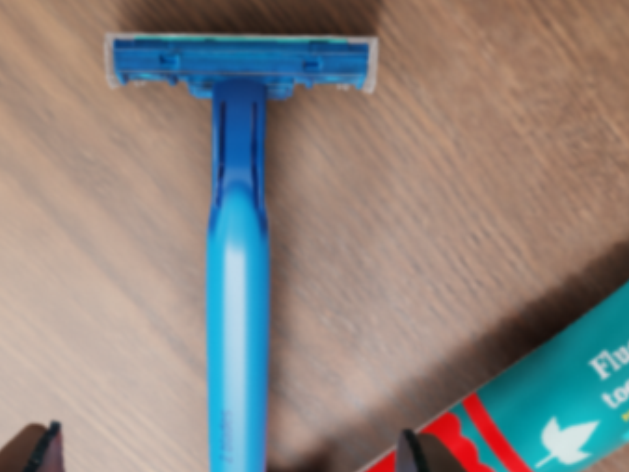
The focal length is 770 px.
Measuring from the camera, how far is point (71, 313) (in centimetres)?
15.2

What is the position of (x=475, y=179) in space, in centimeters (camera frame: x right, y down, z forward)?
(2.9, -1.1, 14.3)

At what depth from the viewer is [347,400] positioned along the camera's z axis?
0.546 feet

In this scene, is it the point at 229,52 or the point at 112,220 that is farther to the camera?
the point at 112,220

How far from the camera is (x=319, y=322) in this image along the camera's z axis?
0.513 feet

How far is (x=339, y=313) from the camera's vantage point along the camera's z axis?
6.12 inches

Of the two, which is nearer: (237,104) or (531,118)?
(237,104)

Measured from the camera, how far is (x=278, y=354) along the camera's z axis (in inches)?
6.29

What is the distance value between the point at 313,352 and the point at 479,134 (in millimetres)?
55

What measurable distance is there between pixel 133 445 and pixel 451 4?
0.372 feet

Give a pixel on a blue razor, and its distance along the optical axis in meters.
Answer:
[237, 151], 0.118 meters

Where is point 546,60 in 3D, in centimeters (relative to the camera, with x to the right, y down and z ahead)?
(3.9, -3.0, 13.3)

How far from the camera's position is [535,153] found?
14.1 centimetres

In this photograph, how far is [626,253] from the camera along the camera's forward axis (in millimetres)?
152

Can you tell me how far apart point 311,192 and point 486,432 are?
56 mm

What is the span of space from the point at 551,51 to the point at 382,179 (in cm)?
3.6

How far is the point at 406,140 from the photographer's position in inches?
5.44
